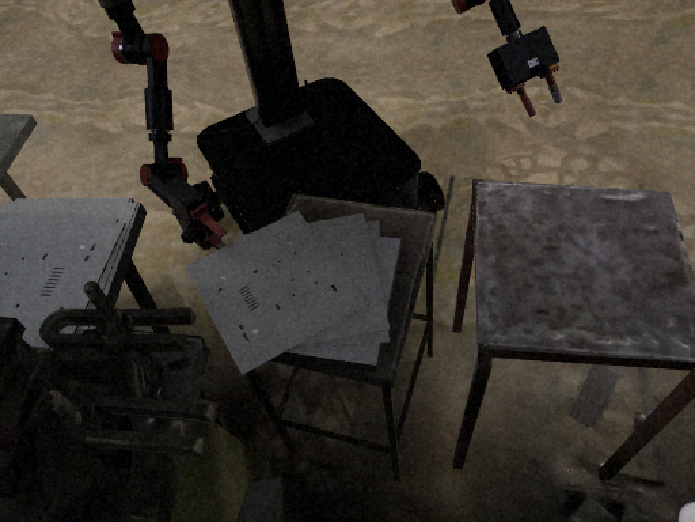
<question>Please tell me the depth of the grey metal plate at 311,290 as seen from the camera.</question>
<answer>~43.6 in</answer>
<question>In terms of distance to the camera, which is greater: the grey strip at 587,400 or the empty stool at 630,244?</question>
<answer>The grey strip</answer>
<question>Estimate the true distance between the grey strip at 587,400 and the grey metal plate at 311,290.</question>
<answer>~36.2 in</answer>
